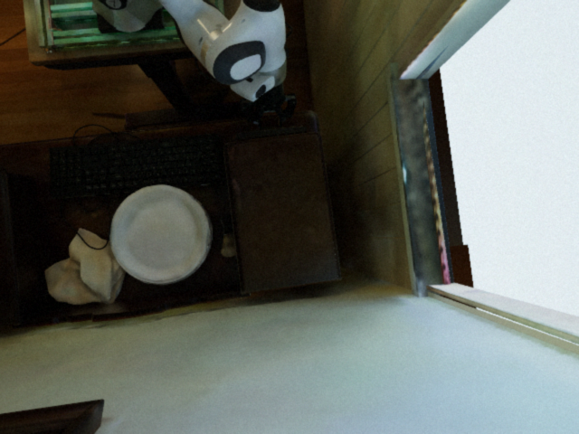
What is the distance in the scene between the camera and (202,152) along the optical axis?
3.301ft

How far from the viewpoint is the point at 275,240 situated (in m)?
0.91

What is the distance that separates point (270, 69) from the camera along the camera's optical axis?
30.41 inches

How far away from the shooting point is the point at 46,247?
0.99 metres

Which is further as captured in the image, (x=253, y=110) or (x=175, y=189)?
(x=253, y=110)

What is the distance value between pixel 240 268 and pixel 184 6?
0.56 metres

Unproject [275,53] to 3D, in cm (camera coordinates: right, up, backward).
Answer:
(-2.8, 32.6, -74.5)

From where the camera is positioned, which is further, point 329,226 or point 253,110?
point 253,110

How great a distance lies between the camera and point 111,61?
3.627 feet

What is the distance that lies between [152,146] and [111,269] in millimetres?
339

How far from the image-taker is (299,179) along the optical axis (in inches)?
36.05

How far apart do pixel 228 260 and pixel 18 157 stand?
627mm

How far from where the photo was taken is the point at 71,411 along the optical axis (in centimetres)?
37.2

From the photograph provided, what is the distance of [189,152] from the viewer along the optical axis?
1001mm

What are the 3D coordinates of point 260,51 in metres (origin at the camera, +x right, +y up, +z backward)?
(-0.055, 0.310, -0.702)

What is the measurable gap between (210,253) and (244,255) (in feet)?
0.52
